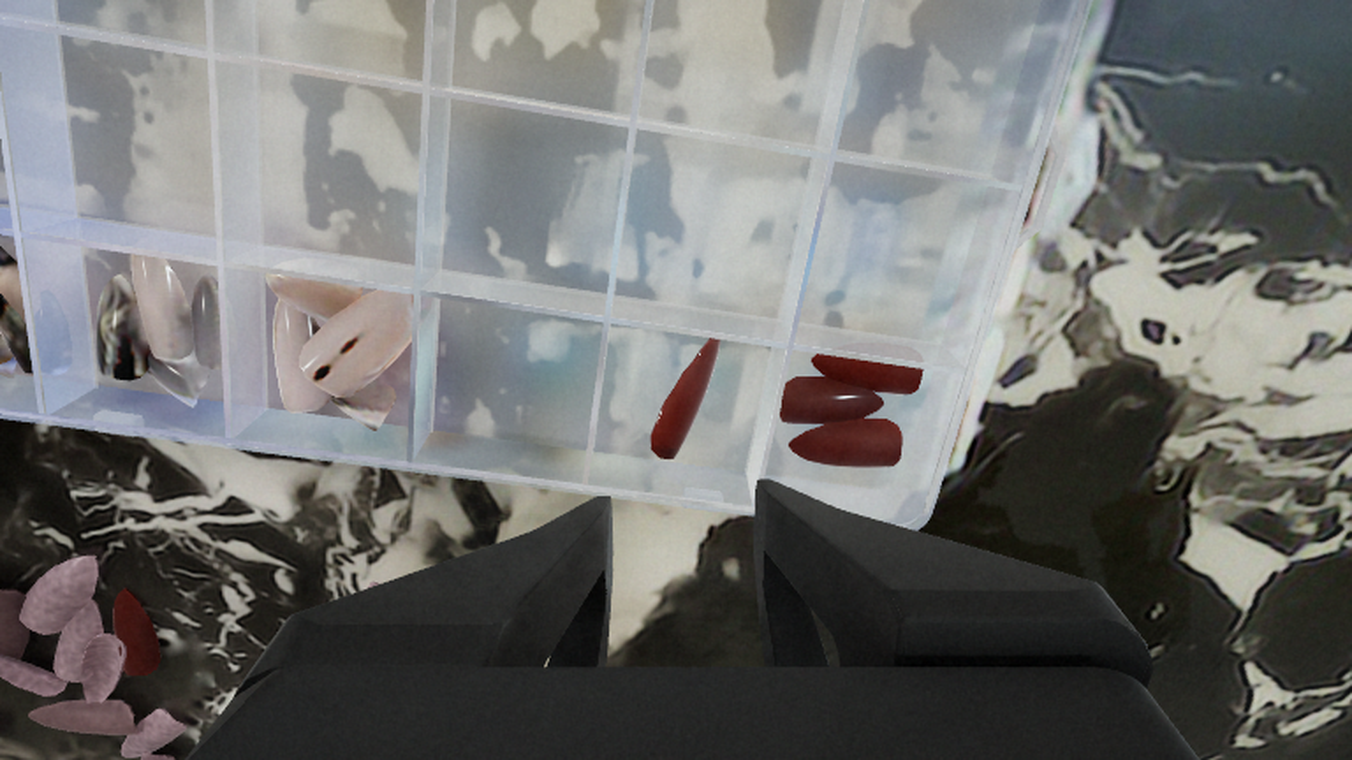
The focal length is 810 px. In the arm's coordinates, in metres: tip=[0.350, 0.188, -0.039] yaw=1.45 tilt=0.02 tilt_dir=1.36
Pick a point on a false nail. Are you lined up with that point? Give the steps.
False nail: at (166, 305)
Going straight down, the gripper lands at: (680, 451)
Error right in the image ≈ -0.096 m
Error up in the image ≈ 0.033 m
Image right, in the arm's axes = (cos(yaw), sin(yaw)) = (cos(1.45), sin(1.45)) = (0.121, 0.993)
Image up, in the arm's axes = (-sin(yaw), cos(yaw)) = (-0.993, 0.121)
Move = error right × image right + error up × image up = -0.096 × (0.121, 0.993) + 0.033 × (-0.993, 0.121) = (-0.044, -0.091) m
Goal = tip + move = (0.350, 0.188) + (-0.044, -0.091) = (0.306, 0.097) m
Distance to move = √((-0.044)² + (-0.091)²) = 0.101 m
Lined up (within 0.02 m)? 0.101 ≥ 0.02, so no
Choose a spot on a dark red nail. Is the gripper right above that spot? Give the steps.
Dark red nail: at (824, 442)
Going straight down, the gripper lands at: (680, 451)
Error right in the image ≈ 0.029 m
Error up in the image ≈ 0.003 m
Image right, in the arm's axes = (cos(yaw), sin(yaw)) = (cos(1.45), sin(1.45)) = (0.121, 0.993)
Image up, in the arm's axes = (-sin(yaw), cos(yaw)) = (-0.993, 0.121)
Move = error right × image right + error up × image up = 0.029 × (0.121, 0.993) + 0.003 × (-0.993, 0.121) = (0.001, 0.029) m
Goal = tip + move = (0.350, 0.188) + (0.001, 0.029) = (0.351, 0.217) m
Distance to move = √(0.001² + 0.029²) = 0.029 m
Lined up (within 0.02 m)? 0.029 ≥ 0.02, so no
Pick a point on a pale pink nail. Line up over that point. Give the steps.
Pale pink nail: at (71, 658)
Going straight down, the gripper lands at: (680, 451)
Error right in the image ≈ -0.137 m
Error up in the image ≈ -0.050 m
Image right, in the arm's axes = (cos(yaw), sin(yaw)) = (cos(1.45), sin(1.45)) = (0.121, 0.993)
Image up, in the arm's axes = (-sin(yaw), cos(yaw)) = (-0.993, 0.121)
Move = error right × image right + error up × image up = -0.137 × (0.121, 0.993) + (-0.050) × (-0.993, 0.121) = (0.033, -0.142) m
Goal = tip + move = (0.350, 0.188) + (0.033, -0.142) = (0.383, 0.046) m
Distance to move = √(0.033² + (-0.142)²) = 0.146 m
Lined up to begin with (within 0.02 m)? 0.146 ≥ 0.02, so no
